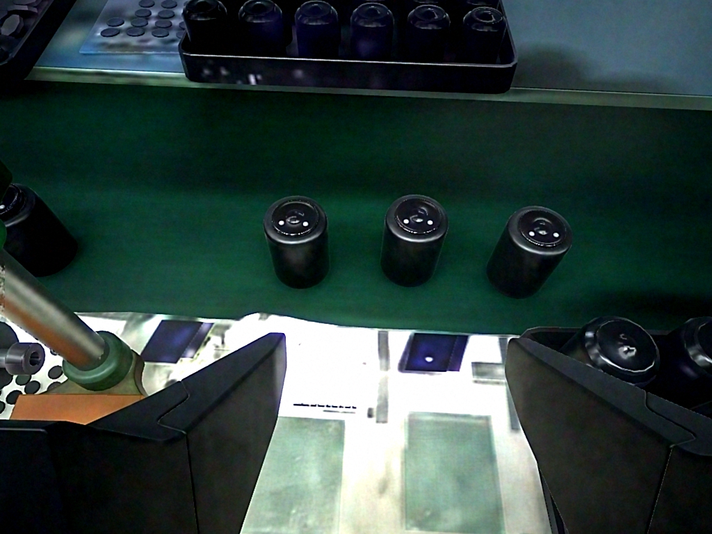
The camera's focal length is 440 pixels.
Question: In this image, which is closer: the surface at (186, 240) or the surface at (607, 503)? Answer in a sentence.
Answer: The surface at (607, 503) is nearer.

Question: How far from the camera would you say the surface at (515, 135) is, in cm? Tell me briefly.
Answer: Around 62.5 centimeters.

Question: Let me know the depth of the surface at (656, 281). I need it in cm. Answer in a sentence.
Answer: It's about 49.5 centimeters away.

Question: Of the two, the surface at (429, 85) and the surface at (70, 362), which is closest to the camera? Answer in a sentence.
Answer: I'd say the surface at (70, 362).

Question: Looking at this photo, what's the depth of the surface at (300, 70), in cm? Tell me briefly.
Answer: Around 62.1 centimeters.

